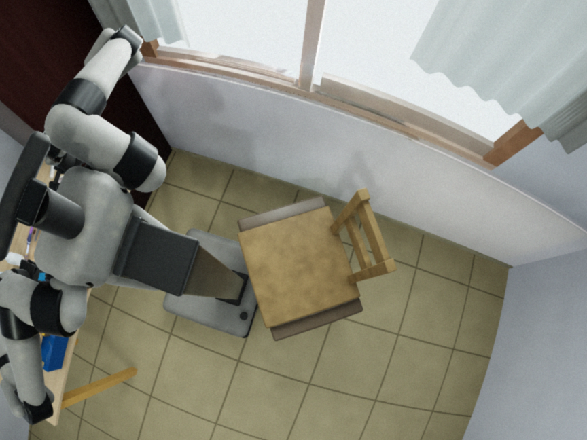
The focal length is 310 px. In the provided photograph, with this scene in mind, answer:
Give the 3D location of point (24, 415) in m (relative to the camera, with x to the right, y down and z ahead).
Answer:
(-0.559, 0.405, 0.374)

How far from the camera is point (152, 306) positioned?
1.63m

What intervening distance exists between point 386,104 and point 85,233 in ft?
3.07

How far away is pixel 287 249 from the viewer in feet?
4.02

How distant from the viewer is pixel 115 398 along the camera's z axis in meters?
1.45

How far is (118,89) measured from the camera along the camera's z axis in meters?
1.14

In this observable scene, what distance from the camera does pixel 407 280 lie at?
1.78 m

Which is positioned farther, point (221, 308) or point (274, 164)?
point (274, 164)

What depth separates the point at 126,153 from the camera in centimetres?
46.2

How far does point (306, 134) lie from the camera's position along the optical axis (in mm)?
1280

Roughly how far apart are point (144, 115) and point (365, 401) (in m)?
2.02

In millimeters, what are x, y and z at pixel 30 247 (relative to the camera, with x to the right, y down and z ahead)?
(-978, 93, 856)

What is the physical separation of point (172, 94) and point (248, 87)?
16.56 inches

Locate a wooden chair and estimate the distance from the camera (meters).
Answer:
[324,286], 1.197 meters

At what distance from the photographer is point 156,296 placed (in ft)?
5.41

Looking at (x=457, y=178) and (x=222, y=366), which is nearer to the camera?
(x=457, y=178)

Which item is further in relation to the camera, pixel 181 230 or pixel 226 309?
pixel 181 230

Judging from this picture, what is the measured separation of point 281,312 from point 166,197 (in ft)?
3.65
